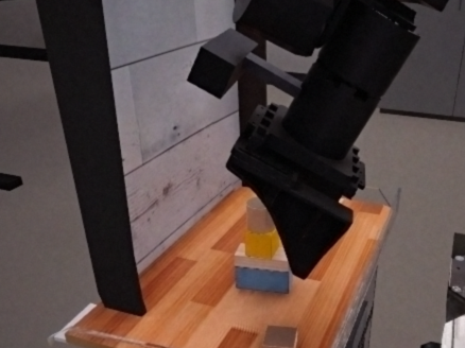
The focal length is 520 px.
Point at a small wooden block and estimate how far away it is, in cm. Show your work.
Position in the image: (283, 343)
Edges: (263, 340), (296, 343)
Span in pixels = √((296 − 263)² + (343 − 340)²) = 33 px
Real span ≈ 3.0 cm
Distance = focal length × real span / span in pixels = 520 × 3.0 / 33 = 47.3 cm
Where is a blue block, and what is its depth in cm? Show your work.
Position in the image: (252, 276)
Edges: (234, 279), (292, 281)
Span in pixels = √((292 − 234)² + (281 − 279)²) = 58 px
Real span ≈ 6.4 cm
Distance = focal length × real span / span in pixels = 520 × 6.4 / 58 = 57.4 cm
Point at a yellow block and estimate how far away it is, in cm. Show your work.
Position in the image: (270, 246)
Edges: (245, 245), (278, 243)
Span in pixels = √((278 − 245)² + (245 − 243)²) = 33 px
Real span ≈ 3.7 cm
Distance = focal length × real span / span in pixels = 520 × 3.7 / 33 = 58.3 cm
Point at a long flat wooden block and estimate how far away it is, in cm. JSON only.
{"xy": [274, 264], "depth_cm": 55.0}
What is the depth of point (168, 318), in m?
0.526
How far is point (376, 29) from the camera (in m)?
0.335
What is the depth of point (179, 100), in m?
0.615
